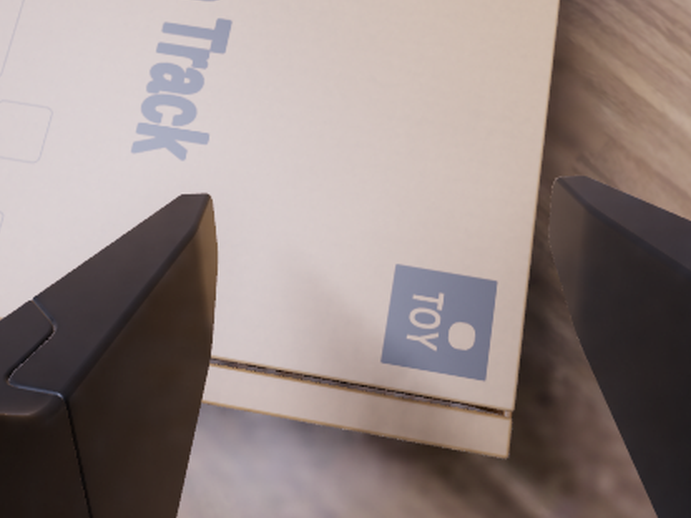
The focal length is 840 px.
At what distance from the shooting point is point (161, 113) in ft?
0.560

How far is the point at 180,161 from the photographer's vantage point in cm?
16.9

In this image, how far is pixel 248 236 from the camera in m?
0.167

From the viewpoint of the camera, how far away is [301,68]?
0.562ft

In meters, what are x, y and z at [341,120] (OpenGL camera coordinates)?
(-0.001, 0.029, -0.170)

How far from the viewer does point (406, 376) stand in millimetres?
163

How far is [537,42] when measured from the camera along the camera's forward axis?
0.561 feet

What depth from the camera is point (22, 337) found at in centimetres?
7.2

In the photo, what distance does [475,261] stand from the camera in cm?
16.5

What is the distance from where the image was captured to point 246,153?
0.555 ft
